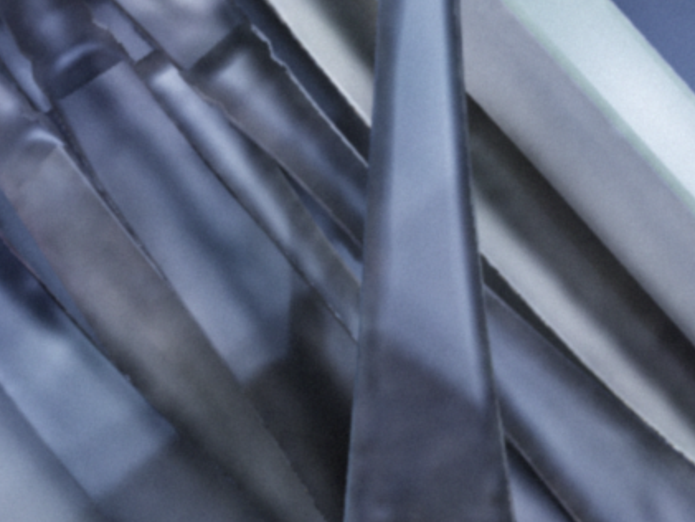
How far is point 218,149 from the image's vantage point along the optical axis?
0.15m

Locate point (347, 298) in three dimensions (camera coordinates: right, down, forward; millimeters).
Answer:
(0, 5, 147)

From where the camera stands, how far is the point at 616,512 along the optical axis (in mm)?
141

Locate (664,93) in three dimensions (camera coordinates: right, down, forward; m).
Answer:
(0.034, -0.018, 0.108)

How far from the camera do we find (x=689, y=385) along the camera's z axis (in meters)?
0.14

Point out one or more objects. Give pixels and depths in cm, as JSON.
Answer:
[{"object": "knife", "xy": [573, 427], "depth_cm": 14.2}]

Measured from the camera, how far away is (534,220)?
0.14 metres

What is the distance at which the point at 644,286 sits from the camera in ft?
0.47

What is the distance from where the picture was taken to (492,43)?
0.12m

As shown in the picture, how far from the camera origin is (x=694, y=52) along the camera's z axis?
0.500ft

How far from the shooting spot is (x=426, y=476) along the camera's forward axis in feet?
0.26
